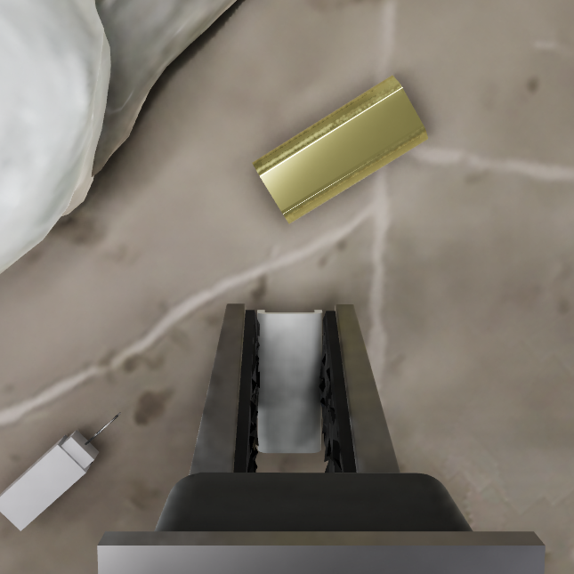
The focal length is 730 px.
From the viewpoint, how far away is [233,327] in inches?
5.76

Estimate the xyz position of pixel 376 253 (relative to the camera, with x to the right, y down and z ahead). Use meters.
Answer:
(0.022, -0.008, 0.181)

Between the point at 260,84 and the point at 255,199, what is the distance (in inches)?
1.06

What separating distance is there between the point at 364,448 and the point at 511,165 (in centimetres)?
9.3

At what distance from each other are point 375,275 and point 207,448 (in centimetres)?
8.1

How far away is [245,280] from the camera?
0.18 meters

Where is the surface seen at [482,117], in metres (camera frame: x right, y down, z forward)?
(0.047, -0.041, 0.176)

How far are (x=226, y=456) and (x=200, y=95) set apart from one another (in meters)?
0.10

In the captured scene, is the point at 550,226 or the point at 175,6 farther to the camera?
the point at 550,226

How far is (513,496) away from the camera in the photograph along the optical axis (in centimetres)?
19.2

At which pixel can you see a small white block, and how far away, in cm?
(57,476), 18.2 cm

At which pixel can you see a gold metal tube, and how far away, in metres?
[391,133], 0.164 metres

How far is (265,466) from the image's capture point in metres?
0.19

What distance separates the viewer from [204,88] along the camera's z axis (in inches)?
6.86

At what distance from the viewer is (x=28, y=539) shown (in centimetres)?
19.2

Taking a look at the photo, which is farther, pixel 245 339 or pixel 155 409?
pixel 155 409

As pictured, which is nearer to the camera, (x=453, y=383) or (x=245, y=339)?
(x=245, y=339)

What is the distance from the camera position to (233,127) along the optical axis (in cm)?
17.6

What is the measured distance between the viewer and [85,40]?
0.12 meters
